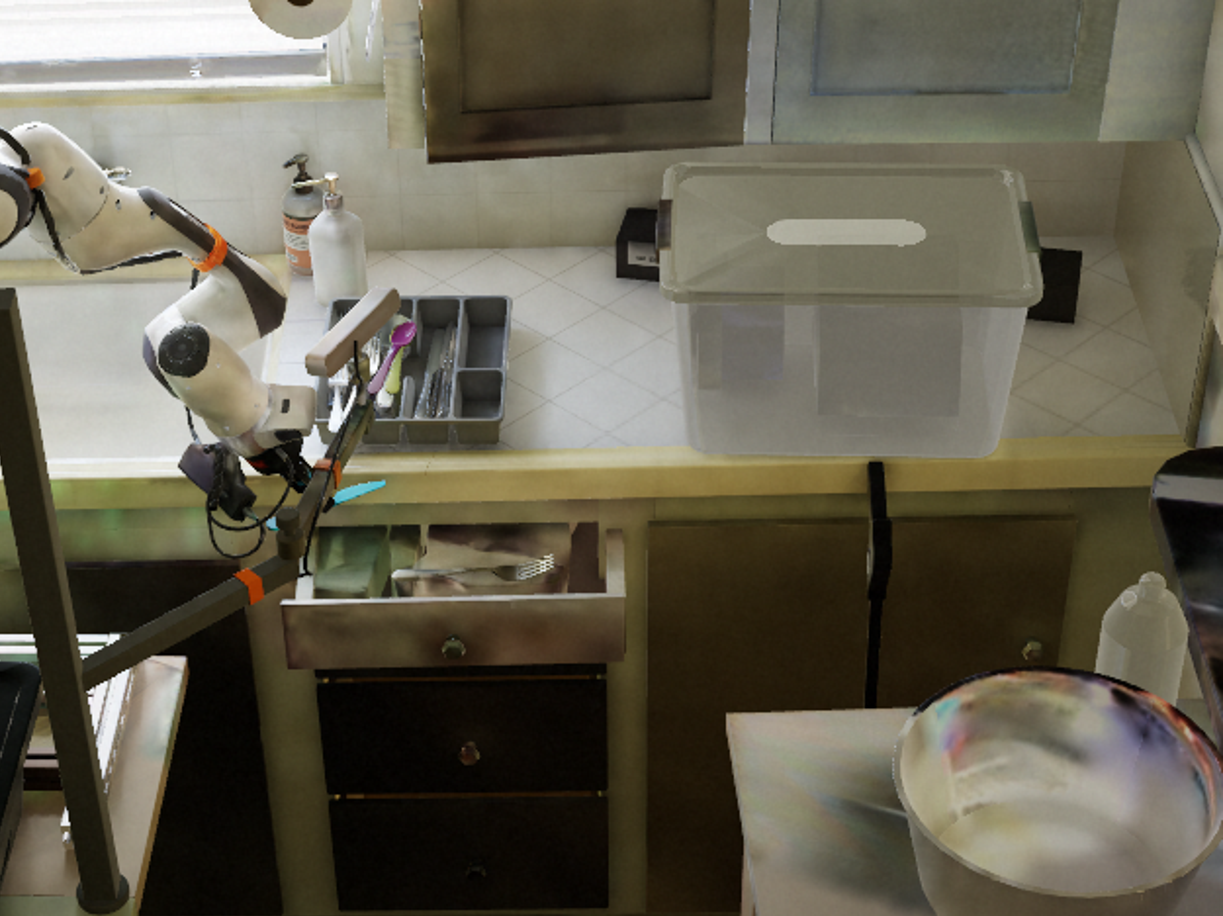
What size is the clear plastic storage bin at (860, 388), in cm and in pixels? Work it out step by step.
True size: about 41.5 cm
Edges: (679, 377), (1011, 383)
Size in the image = sqrt((1011 - 679)^2 + (383 - 377)^2) = 332 px
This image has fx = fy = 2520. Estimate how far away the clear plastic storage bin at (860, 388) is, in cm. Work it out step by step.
Distance = focal length * true size / size in the image = 2520 * 41.5 / 332 = 315.0 cm
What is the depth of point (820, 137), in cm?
324.8
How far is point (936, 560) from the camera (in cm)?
334.2
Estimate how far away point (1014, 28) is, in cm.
315.5
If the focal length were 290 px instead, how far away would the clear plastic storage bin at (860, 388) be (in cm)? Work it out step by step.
Distance = focal length * true size / size in the image = 290 * 41.5 / 332 = 36.2 cm
